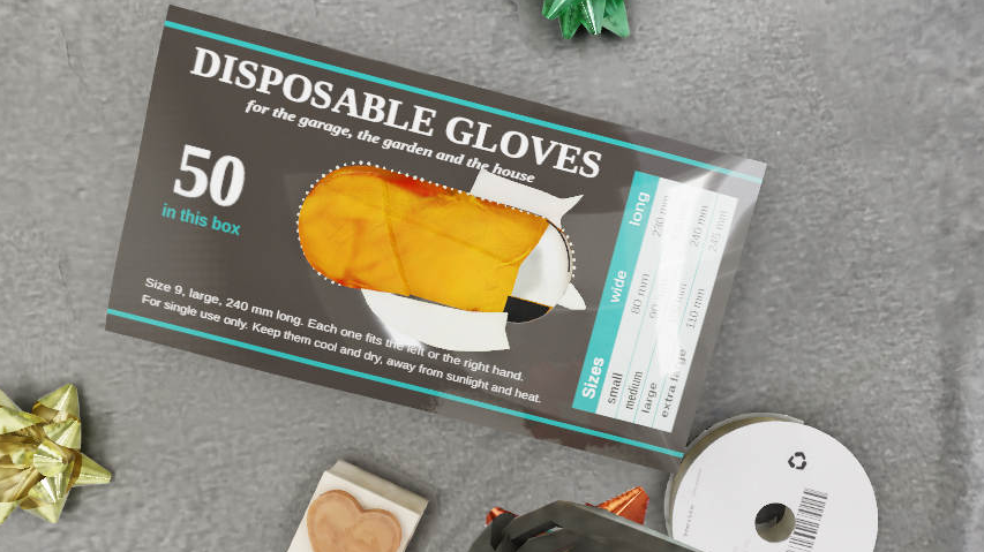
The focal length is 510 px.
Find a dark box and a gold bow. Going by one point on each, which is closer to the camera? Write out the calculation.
Dark box: pixel (692, 218), depth ≈ 20.2 cm
Gold bow: pixel (20, 444), depth ≈ 25.3 cm
Depths: 20.2 < 25.3
Closer: dark box
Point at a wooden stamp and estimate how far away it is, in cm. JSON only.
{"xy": [342, 551], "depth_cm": 24.8}
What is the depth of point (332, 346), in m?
0.20
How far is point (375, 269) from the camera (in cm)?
19.9
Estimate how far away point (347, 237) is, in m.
0.20
